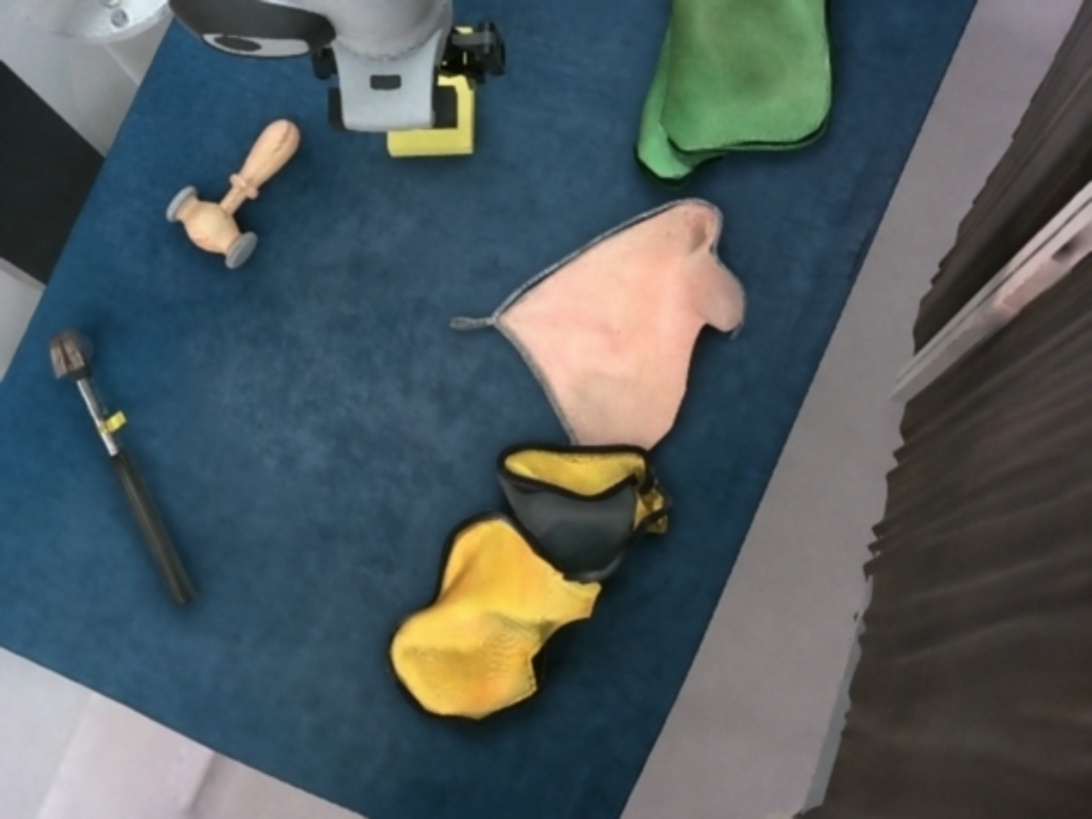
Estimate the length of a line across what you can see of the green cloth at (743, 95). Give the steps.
Actual span ≈ 14.7 cm
Opposite edges: (647, 95), (832, 95)
Span in the image = 832 - 647 = 185 px
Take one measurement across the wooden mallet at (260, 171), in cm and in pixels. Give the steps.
Actual span ≈ 12.3 cm
Opposite edges: (196, 244), (298, 129)
Span in the image = √((298 - 196)² + (244 - 129)²) = 154 px
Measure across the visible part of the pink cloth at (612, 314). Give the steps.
Actual span ≈ 16.0 cm
Opposite edges: (576, 250), (673, 422)
Span in the image = √((673 - 576)² + (422 - 250)²) = 197 px
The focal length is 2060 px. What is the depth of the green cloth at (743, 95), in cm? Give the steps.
Distance = focal length · actual span / span in the image = 2060 · 14.7 / 185 = 163.7 cm
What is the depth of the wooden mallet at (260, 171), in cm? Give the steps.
Distance = focal length · actual span / span in the image = 2060 · 12.3 / 154 = 164.5 cm
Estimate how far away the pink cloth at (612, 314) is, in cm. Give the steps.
Distance = focal length · actual span / span in the image = 2060 · 16.0 / 197 = 167.3 cm
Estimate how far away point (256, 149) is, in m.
1.64
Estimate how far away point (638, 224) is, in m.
1.64
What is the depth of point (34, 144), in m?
1.88
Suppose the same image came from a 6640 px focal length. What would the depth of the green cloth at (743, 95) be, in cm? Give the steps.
Distance = focal length · actual span / span in the image = 6640 · 14.7 / 185 = 527.6 cm
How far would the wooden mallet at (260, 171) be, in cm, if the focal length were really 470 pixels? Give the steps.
Distance = focal length · actual span / span in the image = 470 · 12.3 / 154 = 37.5 cm
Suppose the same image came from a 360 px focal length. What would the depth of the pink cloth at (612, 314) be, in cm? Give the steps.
Distance = focal length · actual span / span in the image = 360 · 16.0 / 197 = 29.2 cm
